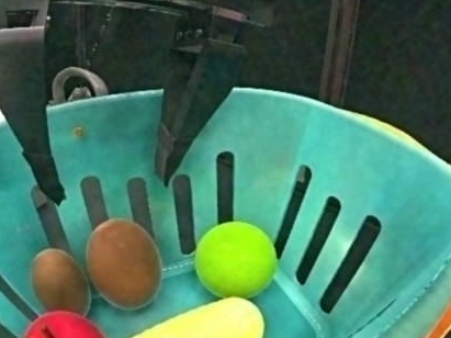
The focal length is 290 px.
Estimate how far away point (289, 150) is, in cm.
20.2
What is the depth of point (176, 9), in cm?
12.1
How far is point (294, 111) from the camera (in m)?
0.19
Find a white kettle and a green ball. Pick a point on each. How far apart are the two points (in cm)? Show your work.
White kettle: at (60, 97), depth ≈ 35.2 cm
Green ball: at (243, 265), depth ≈ 16.9 cm
Difference in the image plane ≈ 34.8 cm
Depth difference = 35.2 − 16.9 = 18.3 cm
Straight-line distance = √(difference in the image plane² + depth difference²) = √(34.8² + 18.3²) = 39.3 cm
